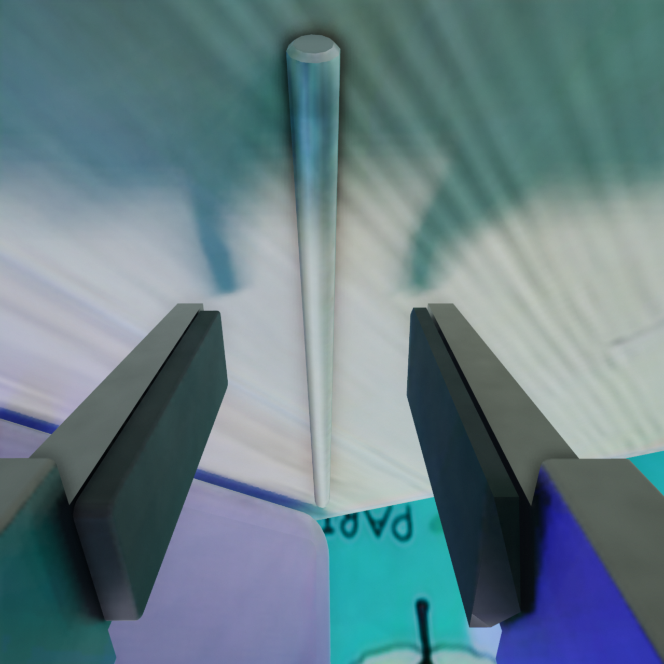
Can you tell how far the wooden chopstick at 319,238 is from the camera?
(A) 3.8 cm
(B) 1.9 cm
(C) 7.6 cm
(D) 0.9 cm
(C) 7.6 cm
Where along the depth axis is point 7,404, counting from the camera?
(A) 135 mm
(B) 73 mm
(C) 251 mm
(A) 135 mm
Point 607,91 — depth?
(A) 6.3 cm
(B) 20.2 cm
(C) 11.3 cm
(A) 6.3 cm
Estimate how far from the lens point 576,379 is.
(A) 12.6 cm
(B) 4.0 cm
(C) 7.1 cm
(A) 12.6 cm
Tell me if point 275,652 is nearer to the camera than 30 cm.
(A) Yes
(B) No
(A) Yes
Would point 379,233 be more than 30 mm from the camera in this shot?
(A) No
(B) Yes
(B) Yes
